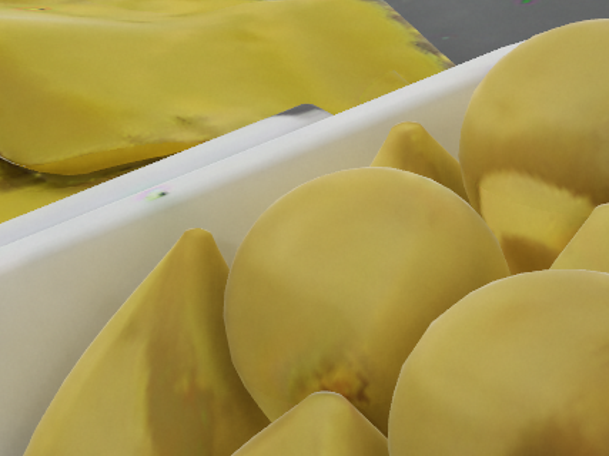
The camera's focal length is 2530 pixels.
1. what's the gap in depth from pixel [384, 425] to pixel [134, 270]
2.8 inches.
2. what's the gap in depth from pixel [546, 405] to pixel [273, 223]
2.6 inches.
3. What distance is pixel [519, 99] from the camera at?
19.8 inches.
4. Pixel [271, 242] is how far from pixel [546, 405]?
3.2 inches.
